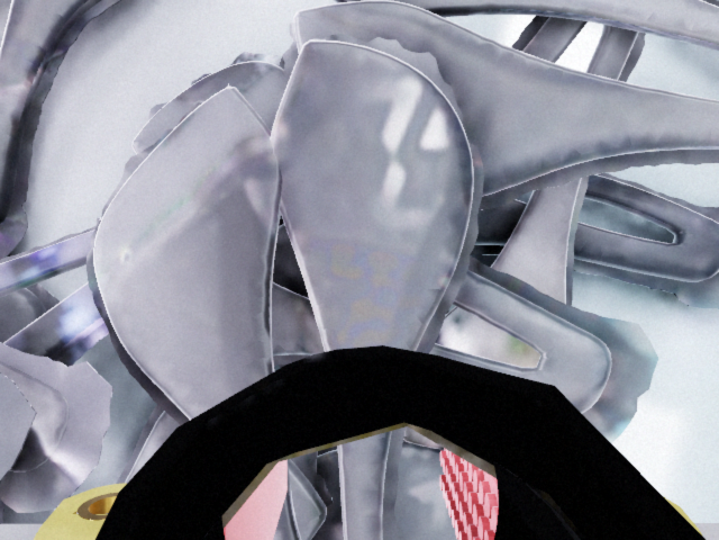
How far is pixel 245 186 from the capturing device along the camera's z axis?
203 millimetres

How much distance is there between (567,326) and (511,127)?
7.7 cm

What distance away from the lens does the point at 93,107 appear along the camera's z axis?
301 mm

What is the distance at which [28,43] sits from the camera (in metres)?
0.272

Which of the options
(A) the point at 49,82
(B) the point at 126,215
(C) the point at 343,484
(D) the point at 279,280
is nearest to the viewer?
(C) the point at 343,484

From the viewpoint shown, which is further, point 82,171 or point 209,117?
point 82,171

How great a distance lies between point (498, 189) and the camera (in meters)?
0.226

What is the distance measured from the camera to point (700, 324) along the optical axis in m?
0.275

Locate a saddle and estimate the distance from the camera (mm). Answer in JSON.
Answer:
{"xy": [680, 277], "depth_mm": 260}

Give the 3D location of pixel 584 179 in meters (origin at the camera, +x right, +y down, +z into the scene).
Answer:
(0.099, -0.040, 0.252)

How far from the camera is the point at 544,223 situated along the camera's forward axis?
0.243 metres

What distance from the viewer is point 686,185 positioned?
0.289m

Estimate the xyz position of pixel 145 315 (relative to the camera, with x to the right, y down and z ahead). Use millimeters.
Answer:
(-79, 17, 210)

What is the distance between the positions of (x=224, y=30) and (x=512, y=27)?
0.156 meters

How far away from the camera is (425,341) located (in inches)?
8.35

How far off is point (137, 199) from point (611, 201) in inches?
8.10

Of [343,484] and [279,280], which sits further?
[279,280]

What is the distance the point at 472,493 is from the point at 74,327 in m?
0.187
